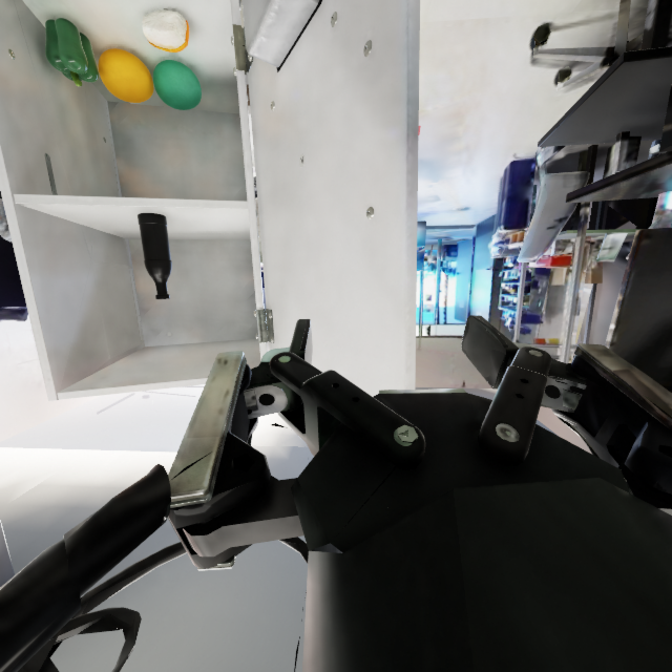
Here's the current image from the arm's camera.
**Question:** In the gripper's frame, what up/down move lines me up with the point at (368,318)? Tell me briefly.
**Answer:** The gripper should go 0.017 m down.

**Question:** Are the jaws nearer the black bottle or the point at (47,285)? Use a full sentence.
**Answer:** From the fingertips, the nearer of the black bottle and the point at (47,285) is the black bottle.

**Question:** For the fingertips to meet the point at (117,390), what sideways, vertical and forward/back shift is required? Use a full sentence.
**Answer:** Relative to the jaws and in their own frame, the point at (117,390) is 0.296 m left, 0.158 m down and 0.141 m forward.

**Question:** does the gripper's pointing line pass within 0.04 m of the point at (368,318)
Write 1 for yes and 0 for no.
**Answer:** 1

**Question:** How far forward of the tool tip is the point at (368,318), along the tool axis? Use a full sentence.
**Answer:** Depth-wise, along the approach, the point at (368,318) lies in front of the fingers by 0.040 m.

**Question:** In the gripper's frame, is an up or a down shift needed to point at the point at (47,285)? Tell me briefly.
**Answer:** It's down.

